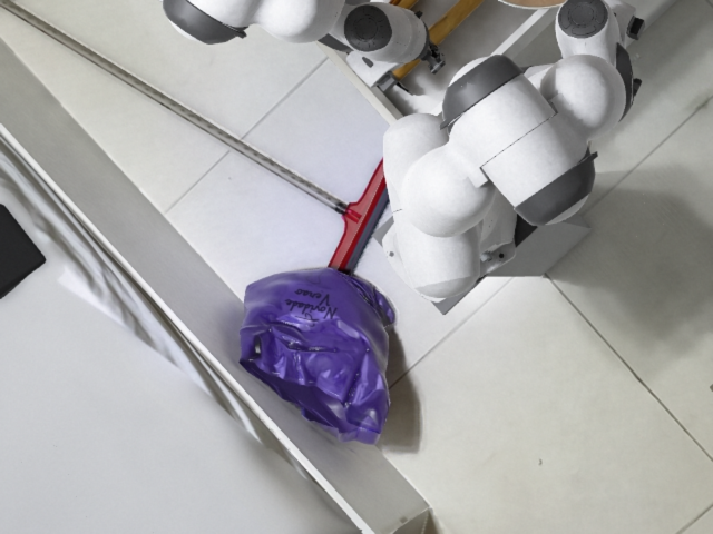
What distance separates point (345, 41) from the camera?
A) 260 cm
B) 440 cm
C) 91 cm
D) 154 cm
A
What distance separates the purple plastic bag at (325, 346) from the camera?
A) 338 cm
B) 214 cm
A
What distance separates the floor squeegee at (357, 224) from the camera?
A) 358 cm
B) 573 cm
A
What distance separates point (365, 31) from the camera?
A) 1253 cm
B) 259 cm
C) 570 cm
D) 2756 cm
B
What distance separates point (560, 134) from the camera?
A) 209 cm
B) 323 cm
A
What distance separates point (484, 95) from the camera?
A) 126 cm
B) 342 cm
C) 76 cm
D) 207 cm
D
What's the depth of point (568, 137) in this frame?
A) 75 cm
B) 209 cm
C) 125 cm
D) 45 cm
B
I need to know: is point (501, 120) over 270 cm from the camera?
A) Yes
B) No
B
